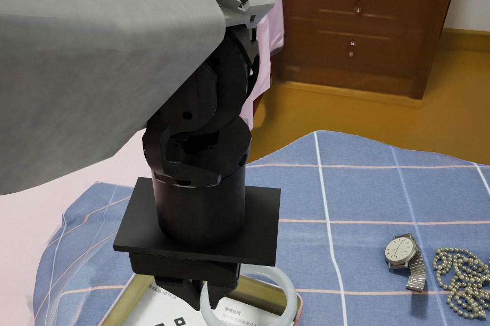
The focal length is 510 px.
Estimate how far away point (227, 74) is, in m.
0.23
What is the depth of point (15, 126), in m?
0.15
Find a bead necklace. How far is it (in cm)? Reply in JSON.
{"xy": [473, 279], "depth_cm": 49.6}
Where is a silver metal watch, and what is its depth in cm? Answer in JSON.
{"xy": [393, 252], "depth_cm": 51.6}
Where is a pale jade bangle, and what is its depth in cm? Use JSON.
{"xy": [290, 289], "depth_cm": 39.6}
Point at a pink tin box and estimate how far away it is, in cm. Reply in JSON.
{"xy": [140, 282], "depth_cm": 47.9}
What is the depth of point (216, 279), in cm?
33.3
